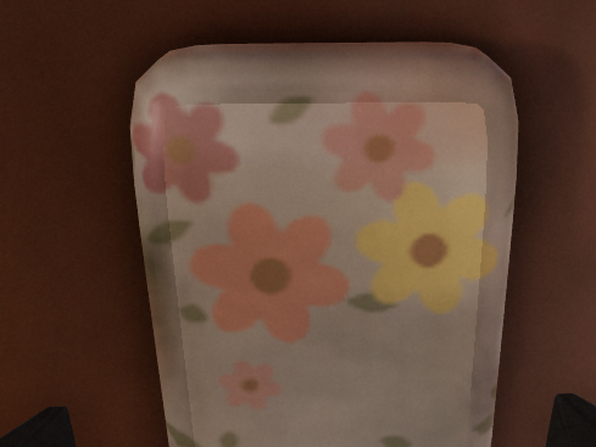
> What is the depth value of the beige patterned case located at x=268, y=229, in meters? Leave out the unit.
0.102
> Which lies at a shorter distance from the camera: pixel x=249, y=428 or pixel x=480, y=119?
pixel x=480, y=119
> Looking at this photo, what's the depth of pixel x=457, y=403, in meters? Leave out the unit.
0.114
